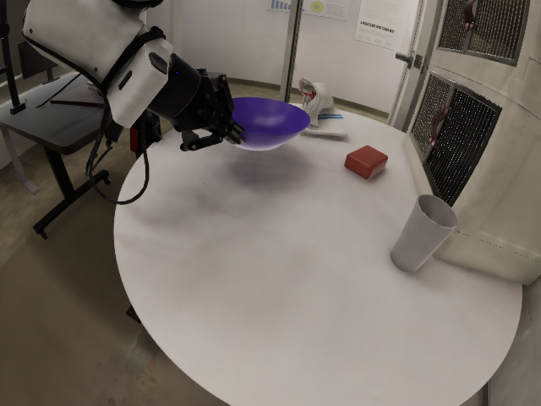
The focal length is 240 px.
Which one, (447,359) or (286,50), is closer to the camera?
(447,359)

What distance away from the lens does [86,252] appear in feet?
3.478

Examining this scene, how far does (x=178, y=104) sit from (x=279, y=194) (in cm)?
22.5

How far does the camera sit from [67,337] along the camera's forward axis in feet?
2.285

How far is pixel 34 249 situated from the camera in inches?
38.40

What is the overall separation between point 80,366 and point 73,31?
3.774ft

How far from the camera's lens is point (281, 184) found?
0.434m

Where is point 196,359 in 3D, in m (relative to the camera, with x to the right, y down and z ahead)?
(-0.074, 0.156, 0.200)

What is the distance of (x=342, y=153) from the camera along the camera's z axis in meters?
0.557

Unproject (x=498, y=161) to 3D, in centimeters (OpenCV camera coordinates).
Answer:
(28.8, -5.3, 20.8)

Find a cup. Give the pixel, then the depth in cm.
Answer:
[412, 252], 27.9 cm

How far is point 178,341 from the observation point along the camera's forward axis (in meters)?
0.212

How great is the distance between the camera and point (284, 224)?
35.9 centimetres

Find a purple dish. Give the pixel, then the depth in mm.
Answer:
(280,116), 496 mm

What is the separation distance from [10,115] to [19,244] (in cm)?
100.5

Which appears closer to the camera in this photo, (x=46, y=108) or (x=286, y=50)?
(x=46, y=108)

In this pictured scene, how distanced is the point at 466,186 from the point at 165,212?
1.501ft

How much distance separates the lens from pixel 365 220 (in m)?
0.383

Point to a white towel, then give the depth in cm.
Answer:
[313,105], 56.7 cm

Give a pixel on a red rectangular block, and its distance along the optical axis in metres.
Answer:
(371, 161), 0.468 metres

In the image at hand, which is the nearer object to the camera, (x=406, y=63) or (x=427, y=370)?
(x=427, y=370)
